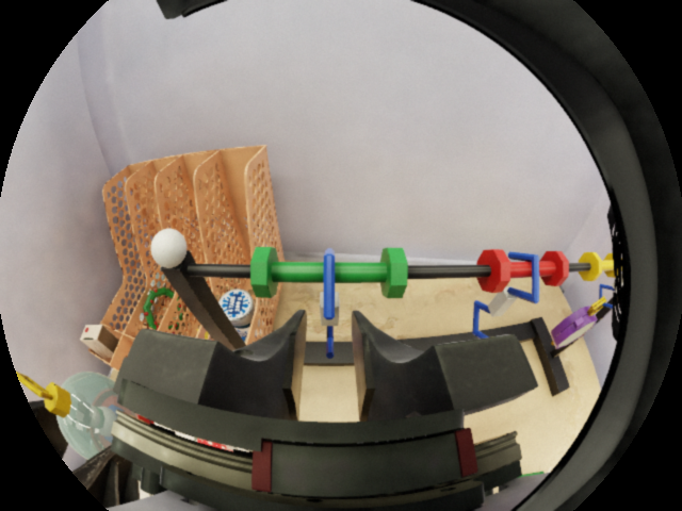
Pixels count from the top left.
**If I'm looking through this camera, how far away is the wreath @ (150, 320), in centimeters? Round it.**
32 cm

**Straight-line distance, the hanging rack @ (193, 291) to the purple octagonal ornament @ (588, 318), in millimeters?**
448 mm

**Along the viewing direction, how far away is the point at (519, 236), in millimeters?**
492 mm

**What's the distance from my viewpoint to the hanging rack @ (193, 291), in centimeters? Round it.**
11 cm

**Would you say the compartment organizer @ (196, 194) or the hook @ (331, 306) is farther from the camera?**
The compartment organizer

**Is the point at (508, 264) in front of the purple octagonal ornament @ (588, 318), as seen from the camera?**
Yes

